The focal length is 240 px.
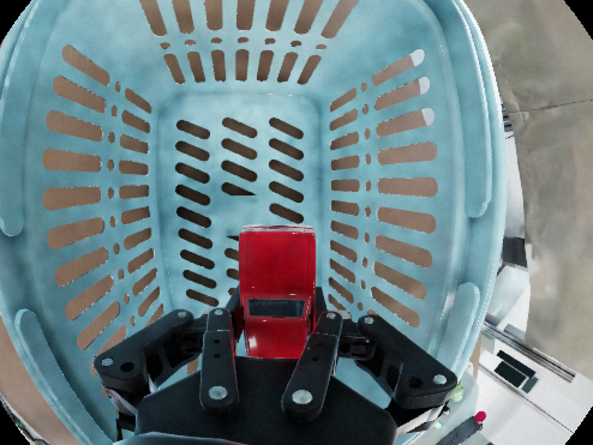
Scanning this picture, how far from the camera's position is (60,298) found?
72 millimetres

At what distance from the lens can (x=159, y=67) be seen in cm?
14.3

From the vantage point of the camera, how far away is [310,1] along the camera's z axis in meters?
0.212

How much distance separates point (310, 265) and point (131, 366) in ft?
0.327

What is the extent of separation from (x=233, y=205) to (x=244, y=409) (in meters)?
0.194

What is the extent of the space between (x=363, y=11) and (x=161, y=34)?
22.8cm

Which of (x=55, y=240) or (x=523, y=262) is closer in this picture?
(x=55, y=240)

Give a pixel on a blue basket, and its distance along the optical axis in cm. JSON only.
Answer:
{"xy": [461, 311], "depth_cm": 9.3}

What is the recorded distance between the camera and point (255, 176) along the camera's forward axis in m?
0.234

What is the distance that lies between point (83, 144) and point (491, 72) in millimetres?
217

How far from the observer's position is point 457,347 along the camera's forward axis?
0.091 m

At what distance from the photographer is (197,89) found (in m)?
0.195

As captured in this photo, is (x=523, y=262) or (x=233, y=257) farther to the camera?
(x=523, y=262)

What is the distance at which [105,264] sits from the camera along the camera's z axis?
0.385ft

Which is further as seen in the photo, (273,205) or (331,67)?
(273,205)

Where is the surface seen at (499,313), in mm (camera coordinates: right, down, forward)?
(1421, 637, 1158)

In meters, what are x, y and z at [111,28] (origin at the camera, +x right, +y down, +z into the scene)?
(-0.109, -0.114, 0.076)

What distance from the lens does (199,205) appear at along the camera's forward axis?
222 millimetres
